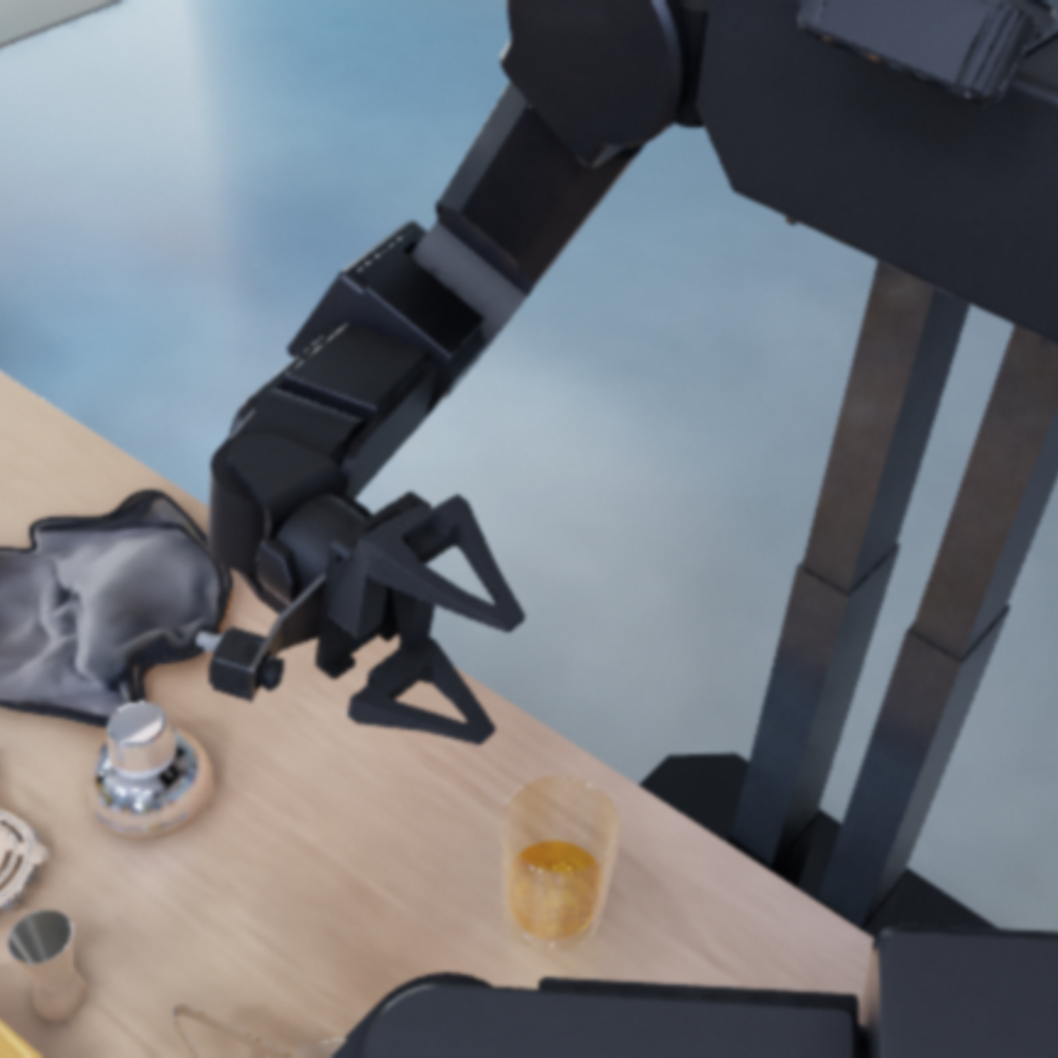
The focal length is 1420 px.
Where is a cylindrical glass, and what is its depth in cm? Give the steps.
Pixel: (540, 826)
Edge pixels: (559, 776), (559, 952)
Size in the image = 952 - 776 = 176 px
True size: about 12.2 cm
Depth = focal length * true size / size in the image = 1420 * 12.2 / 176 = 98.4 cm
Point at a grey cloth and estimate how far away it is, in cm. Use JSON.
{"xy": [52, 637], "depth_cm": 111.1}
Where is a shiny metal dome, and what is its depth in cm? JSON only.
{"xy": [165, 799], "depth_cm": 99.9}
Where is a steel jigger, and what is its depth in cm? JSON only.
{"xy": [60, 985], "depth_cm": 89.3}
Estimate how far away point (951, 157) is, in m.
0.657
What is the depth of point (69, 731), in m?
1.075
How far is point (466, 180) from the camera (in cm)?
90.8
